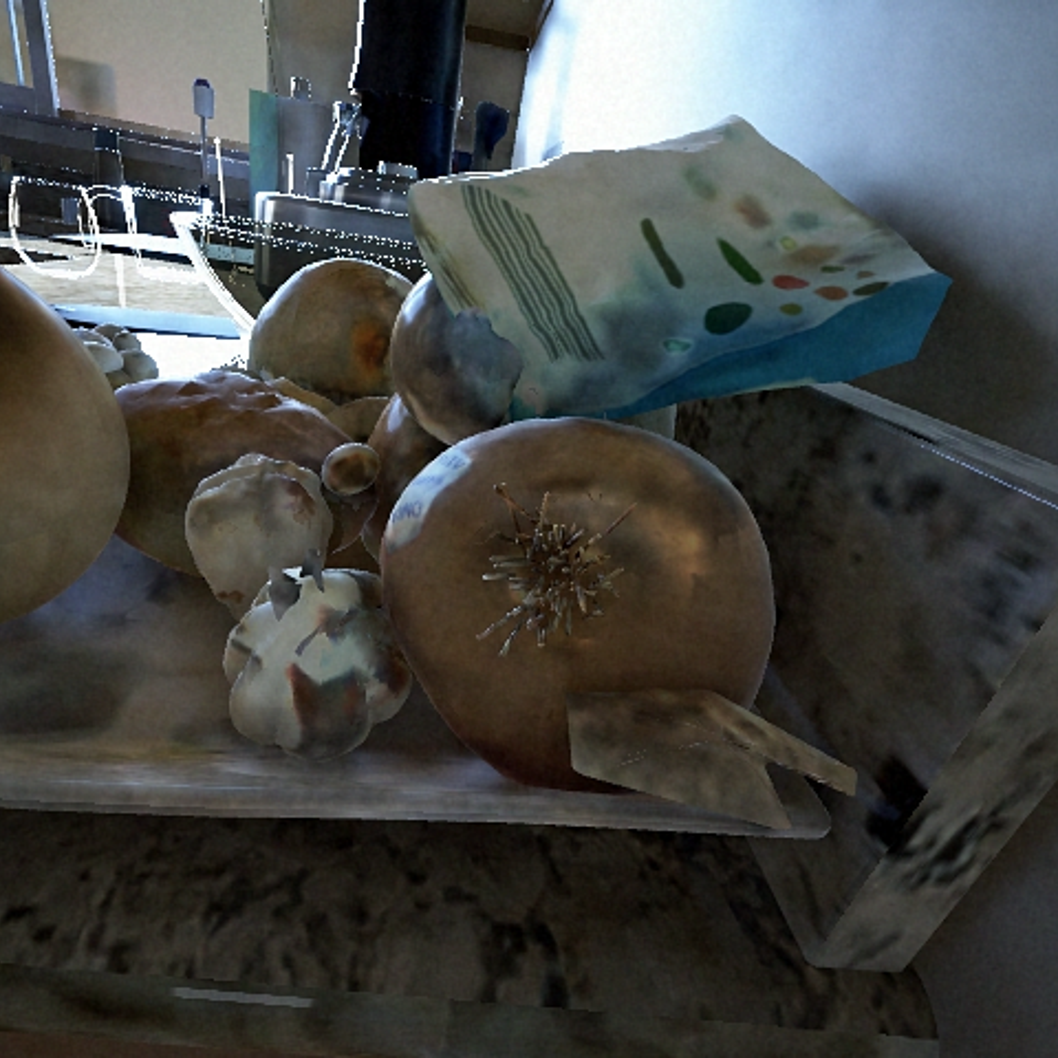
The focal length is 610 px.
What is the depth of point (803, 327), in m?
0.133
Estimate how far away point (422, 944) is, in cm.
11.9
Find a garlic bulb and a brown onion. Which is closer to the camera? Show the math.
Garlic bulb: at (287, 505), depth ≈ 16.5 cm
Brown onion: at (536, 549), depth ≈ 10.8 cm
Depths: 10.8 < 16.5
Answer: brown onion
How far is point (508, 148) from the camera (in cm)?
137.9
